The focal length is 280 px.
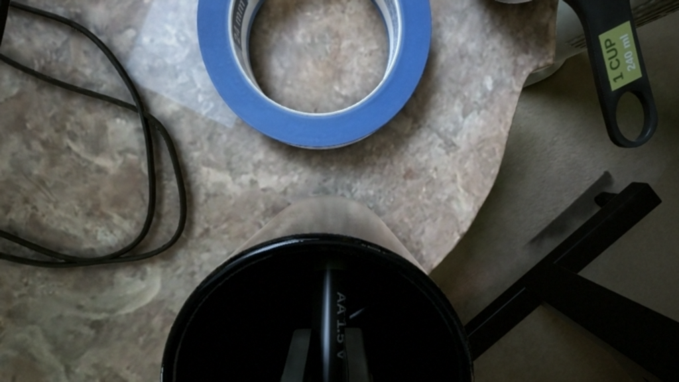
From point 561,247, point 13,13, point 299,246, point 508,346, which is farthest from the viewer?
point 508,346

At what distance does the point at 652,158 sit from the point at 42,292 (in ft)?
3.724

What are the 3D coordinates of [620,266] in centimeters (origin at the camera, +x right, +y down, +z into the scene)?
(75.0, 20.2, 75.7)

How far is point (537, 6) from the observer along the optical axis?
156 millimetres

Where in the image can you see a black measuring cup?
[609, 28]

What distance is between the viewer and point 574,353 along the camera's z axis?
0.781 m

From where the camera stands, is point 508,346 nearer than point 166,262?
No

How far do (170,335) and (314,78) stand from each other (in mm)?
134

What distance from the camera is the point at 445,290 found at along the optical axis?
0.755 m

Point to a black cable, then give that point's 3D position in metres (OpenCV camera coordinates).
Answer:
(4, 6), at (-0.149, -0.082, 0.126)

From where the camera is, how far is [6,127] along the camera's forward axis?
158mm

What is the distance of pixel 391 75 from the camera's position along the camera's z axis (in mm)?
133

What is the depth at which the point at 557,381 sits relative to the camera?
0.789 metres

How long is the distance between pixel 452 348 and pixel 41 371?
0.243 metres

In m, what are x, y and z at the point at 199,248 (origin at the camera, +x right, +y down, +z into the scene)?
(-0.082, 0.034, 0.167)

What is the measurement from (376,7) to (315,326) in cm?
15.9

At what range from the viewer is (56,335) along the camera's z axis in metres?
0.171

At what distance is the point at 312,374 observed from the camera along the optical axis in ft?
0.311

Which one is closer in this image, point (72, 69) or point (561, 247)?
point (72, 69)

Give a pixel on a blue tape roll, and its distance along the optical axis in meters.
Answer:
(396, 86), 0.134 meters
